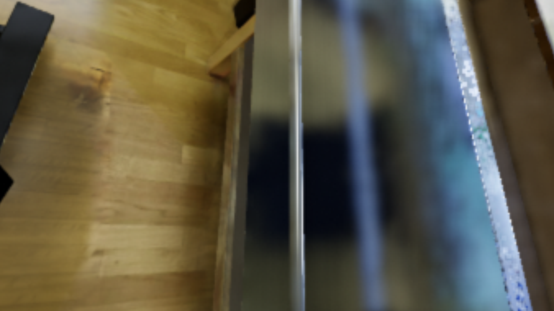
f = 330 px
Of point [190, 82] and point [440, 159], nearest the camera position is point [440, 159].
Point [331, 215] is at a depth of 7.9 inches.
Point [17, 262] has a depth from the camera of 29.5 inches.
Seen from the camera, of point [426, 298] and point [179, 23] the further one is point [179, 23].
